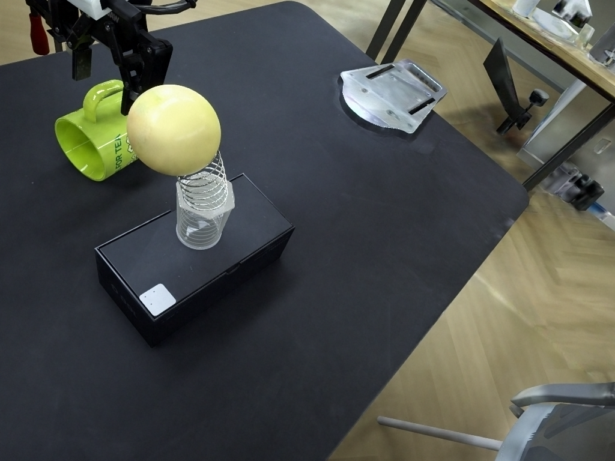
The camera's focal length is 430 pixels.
1. How much distance separates the camera from the silver metal plate at (x=372, y=104)?
Approx. 82.7cm
2. Please tell me the depth of the toy at (x=173, y=123) as seen from the camera.
Approx. 31.9cm
3. how far the toy at (x=173, y=123) from the spot at (x=312, y=275)
Approx. 31.9cm
4. what depth is the black box at (x=143, y=271) at
Approx. 43.3cm
5. Ranking the spot at (x=200, y=328) and the spot at (x=513, y=417) by distance from the camera, which comes out farther?
The spot at (x=513, y=417)
6. The spot at (x=140, y=226) or the spot at (x=312, y=275), which one's closer?
The spot at (x=140, y=226)
7. distance from camera to the spot at (x=77, y=260)?
Approx. 49.6cm
